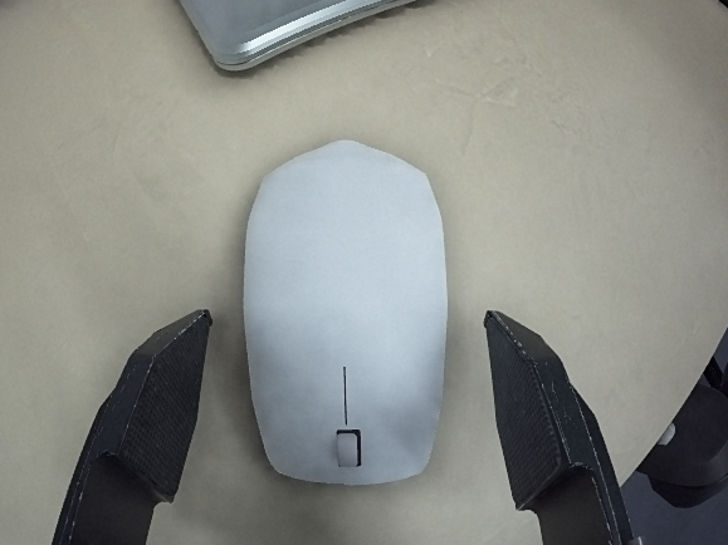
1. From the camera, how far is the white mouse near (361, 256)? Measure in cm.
The white mouse near (361, 256) sits about 10.2cm away.
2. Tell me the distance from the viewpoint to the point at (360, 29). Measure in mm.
I'd estimate 145mm.
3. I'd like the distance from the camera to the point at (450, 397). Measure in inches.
Estimated at 4.8in.
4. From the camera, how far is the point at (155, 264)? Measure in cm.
Estimated at 12.7cm.
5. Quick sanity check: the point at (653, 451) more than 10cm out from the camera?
yep
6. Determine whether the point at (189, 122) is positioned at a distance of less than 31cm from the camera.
yep
